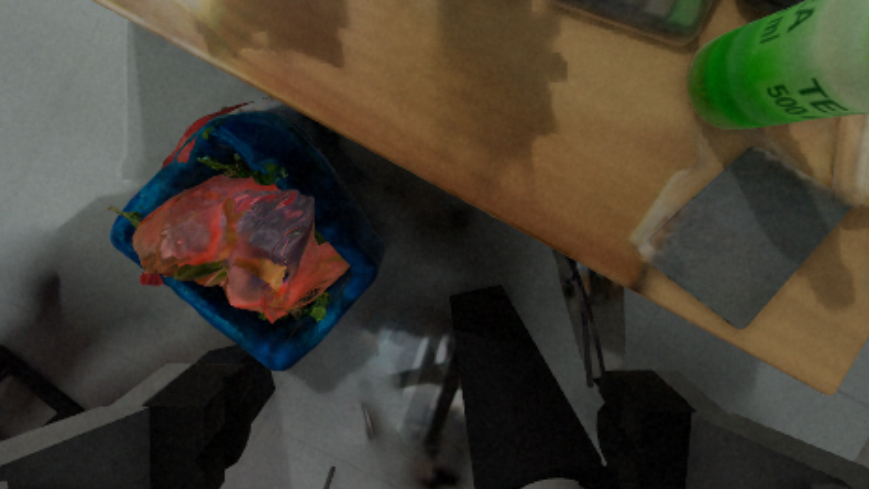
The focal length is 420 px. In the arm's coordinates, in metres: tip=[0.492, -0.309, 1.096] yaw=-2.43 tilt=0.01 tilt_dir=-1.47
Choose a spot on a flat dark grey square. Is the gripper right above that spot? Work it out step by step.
Flat dark grey square: at (693, 248)
Spot straight below the gripper: (431, 183)
Offset right in the picture ≈ 0.219 m
Offset up in the picture ≈ -0.014 m
Picture right, in the arm's axes = (cos(yaw), sin(yaw)) = (cos(-2.43), sin(-2.43)) = (-0.757, -0.653)
Picture up, in the arm's axes = (-sin(yaw), cos(yaw)) = (0.653, -0.757)
Move = offset right · picture right + offset up · picture up = 0.219 · (-0.757, -0.653) + (-0.014) · (0.653, -0.757) = (-0.175, -0.132) m
Goal = tip + move = (0.492, -0.309) + (-0.175, -0.132) = (0.317, -0.441) m
Distance to move = √((-0.175)² + (-0.132)²) = 0.219 m
Lined up (within 0.02 m)? 0.219 ≥ 0.02, so no
